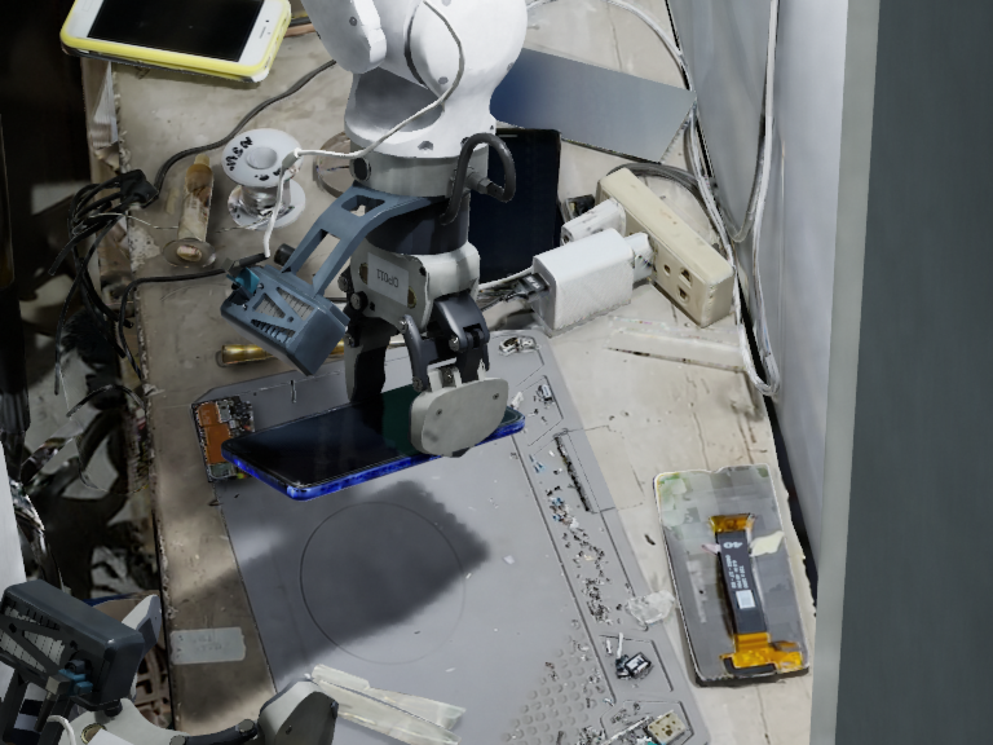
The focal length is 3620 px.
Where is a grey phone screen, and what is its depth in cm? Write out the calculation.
Location: (747, 567)
Endpoints: (673, 583), (789, 559)
Size in pixels = sqrt((789 - 673)^2 + (583 - 559)^2) = 118 px
True size: about 7.0 cm
Distance = focal length * true size / size in pixels = 3620 * 7.0 / 118 = 214.7 cm
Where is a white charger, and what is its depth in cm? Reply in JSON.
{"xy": [581, 267], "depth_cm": 221.2}
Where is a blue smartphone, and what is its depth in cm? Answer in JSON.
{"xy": [295, 453], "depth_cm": 198.2}
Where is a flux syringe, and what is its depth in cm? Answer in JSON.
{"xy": [185, 250], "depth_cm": 229.6}
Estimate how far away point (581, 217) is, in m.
2.255
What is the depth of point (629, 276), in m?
2.238
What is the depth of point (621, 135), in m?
2.353
